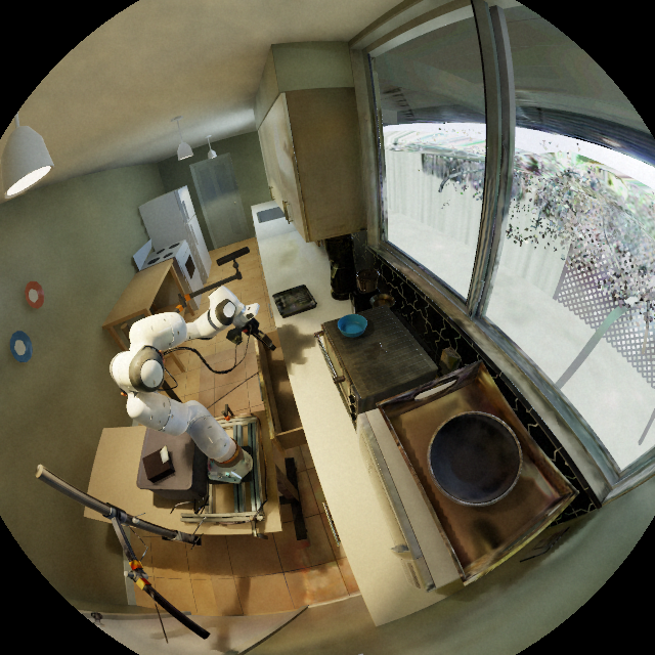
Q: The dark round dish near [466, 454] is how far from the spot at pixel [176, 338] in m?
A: 0.846 m
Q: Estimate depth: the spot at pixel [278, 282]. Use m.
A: 1.946 m
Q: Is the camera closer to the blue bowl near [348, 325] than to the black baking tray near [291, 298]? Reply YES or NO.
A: YES
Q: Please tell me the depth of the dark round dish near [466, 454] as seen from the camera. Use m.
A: 0.535 m
